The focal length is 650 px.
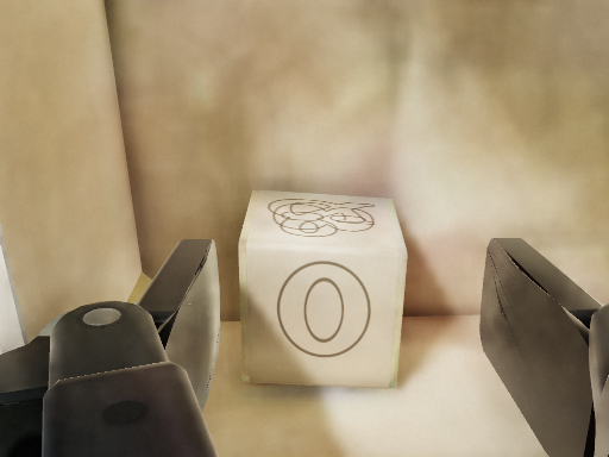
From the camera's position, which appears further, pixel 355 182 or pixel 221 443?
pixel 355 182

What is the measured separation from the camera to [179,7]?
12.5cm

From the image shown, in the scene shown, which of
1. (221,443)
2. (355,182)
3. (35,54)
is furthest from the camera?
(355,182)

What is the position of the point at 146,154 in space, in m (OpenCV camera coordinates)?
(-0.033, -0.016, 0.137)

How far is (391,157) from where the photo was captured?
137mm

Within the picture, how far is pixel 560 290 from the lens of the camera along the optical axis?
9.2 centimetres

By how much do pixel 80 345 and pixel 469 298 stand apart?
102mm

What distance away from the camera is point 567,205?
14.1 cm

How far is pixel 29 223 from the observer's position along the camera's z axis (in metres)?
0.090

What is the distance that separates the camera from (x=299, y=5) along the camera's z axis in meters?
0.125

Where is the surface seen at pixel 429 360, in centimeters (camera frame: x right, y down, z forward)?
(2.6, 2.8, 13.7)

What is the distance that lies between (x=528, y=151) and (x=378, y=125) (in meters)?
0.032

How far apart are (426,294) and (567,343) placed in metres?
0.066

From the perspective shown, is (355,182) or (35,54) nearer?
(35,54)

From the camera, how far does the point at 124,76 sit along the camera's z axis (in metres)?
0.131

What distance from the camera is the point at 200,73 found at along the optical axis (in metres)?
0.130

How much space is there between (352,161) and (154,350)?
0.259 ft

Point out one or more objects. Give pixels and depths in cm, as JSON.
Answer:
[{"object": "wooden cube", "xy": [296, 329], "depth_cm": 12.1}]
